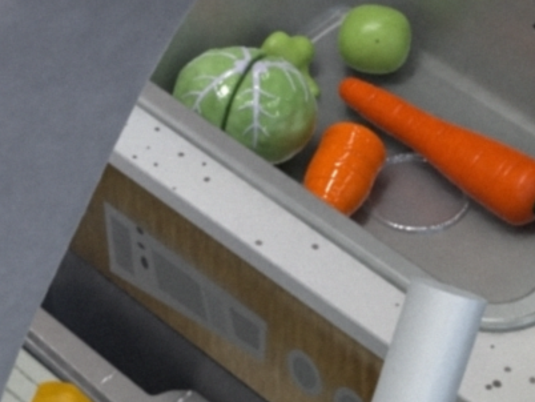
the green round fruit breadth (cm) = 3
